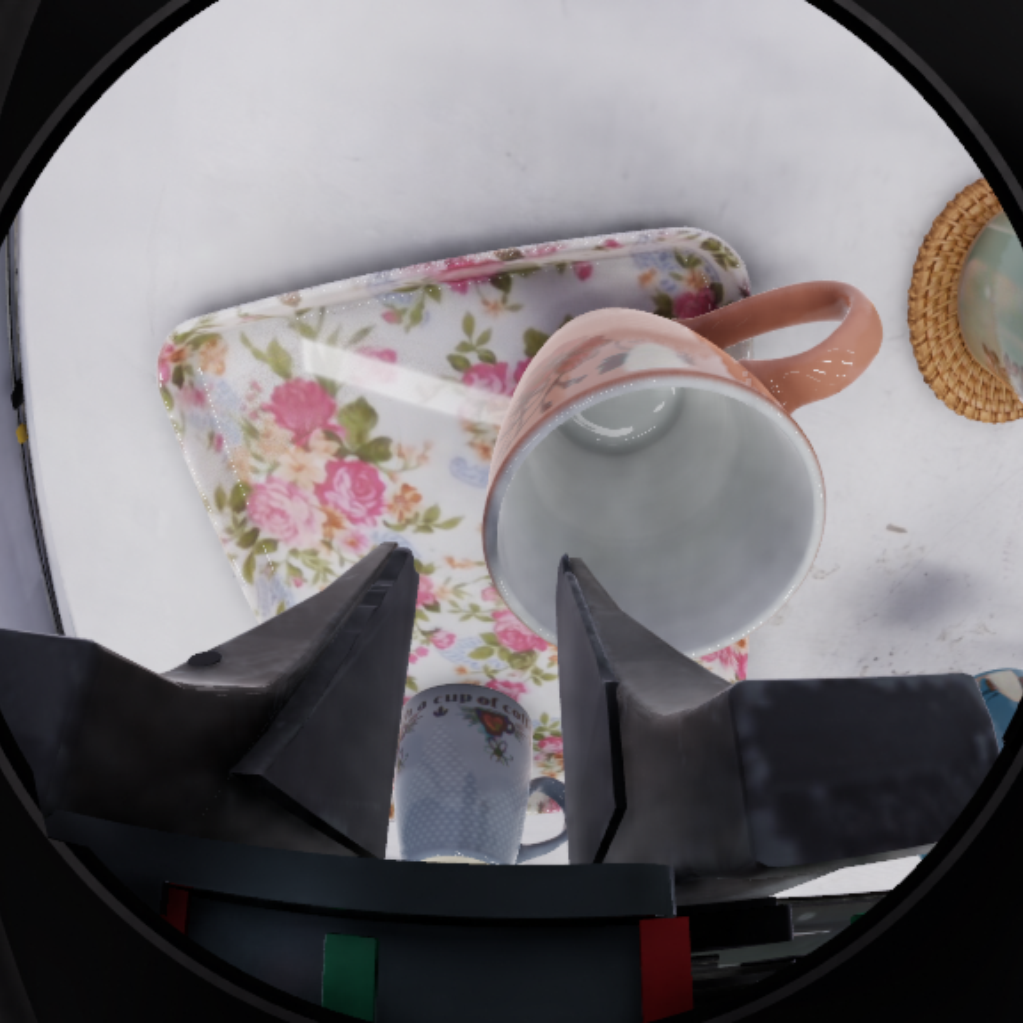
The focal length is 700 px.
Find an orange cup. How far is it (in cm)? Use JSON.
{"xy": [714, 508], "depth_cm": 21.0}
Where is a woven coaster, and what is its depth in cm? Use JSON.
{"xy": [936, 357], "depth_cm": 23.9}
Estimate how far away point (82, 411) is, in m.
0.247
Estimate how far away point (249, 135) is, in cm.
19.7
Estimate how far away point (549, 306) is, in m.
0.232
